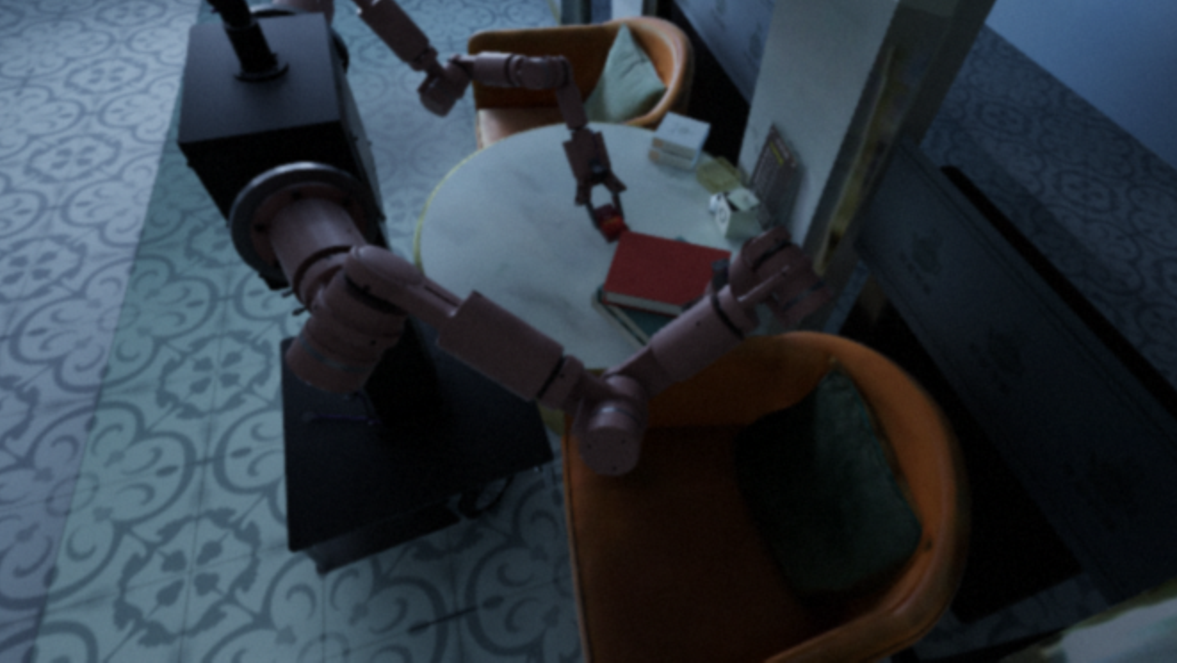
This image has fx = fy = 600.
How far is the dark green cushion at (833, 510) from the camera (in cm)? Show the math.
Real size: about 38.6 cm
Opposite edges: (782, 408), (874, 591)
Apparent size = sqrt((874 - 782)^2 + (591 - 408)^2) = 205 px
Depth = focal length * real size / apparent size = 600 * 38.6 / 205 = 113.0 cm
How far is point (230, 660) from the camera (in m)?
1.390
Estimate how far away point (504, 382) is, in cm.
65.6
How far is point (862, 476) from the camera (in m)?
1.129
